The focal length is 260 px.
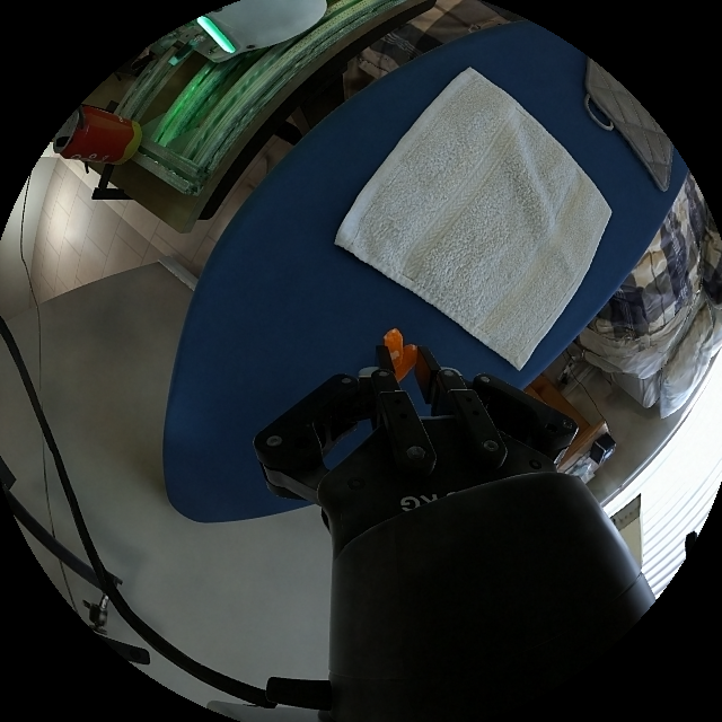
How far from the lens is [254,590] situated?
1.240 feet

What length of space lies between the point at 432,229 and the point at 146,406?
2.366 feet

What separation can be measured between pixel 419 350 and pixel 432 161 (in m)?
0.159

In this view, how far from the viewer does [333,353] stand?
0.243 meters

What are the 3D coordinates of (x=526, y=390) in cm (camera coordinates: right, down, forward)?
(84.4, 15.3, 115.0)

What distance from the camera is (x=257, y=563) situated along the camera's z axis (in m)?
0.439

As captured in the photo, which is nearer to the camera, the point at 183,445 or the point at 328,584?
the point at 183,445

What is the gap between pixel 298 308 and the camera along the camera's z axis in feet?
0.737

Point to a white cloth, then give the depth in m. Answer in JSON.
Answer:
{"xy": [537, 221], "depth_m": 0.178}

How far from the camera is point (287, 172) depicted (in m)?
0.175

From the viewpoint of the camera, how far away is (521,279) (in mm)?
204

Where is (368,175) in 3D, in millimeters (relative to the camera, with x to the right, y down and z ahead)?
(6, -151, 177)

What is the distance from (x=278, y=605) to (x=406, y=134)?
793 millimetres

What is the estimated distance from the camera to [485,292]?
212 millimetres

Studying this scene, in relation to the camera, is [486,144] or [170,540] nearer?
[486,144]

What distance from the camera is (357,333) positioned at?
23.5cm

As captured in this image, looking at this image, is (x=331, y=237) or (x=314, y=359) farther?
(x=314, y=359)

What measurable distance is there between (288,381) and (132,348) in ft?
2.237
